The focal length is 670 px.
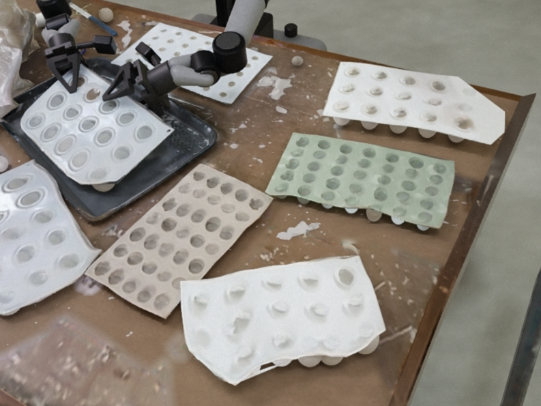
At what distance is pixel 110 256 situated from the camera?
1.117 m

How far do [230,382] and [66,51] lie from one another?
0.815 meters

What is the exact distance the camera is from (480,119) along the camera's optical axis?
1.298 m

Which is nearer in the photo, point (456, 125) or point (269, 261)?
point (269, 261)

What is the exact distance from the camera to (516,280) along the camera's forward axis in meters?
1.672

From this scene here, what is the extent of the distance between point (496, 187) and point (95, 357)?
0.752m

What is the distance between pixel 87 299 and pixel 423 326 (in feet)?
1.753

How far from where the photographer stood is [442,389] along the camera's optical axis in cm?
147.7

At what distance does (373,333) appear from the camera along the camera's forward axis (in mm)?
975

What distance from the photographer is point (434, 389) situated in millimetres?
1478

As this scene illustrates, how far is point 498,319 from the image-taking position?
1595 millimetres

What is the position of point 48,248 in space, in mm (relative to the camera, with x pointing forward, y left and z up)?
(1123, 377, -77)

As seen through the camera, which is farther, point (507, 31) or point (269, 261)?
point (507, 31)

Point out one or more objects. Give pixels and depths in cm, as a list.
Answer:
- white wavy mold sheet (265,305): 101.0 cm
- white cavity mold sheet (432,96): 134.9 cm
- green mold sheet (404,197): 119.2 cm
- beige mold sheet (185,211): 118.6 cm

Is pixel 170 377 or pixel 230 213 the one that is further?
pixel 230 213

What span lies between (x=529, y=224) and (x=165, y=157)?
39.99 inches

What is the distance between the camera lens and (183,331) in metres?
1.043

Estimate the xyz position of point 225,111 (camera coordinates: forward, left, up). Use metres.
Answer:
(1.409, 0.095, 0.192)
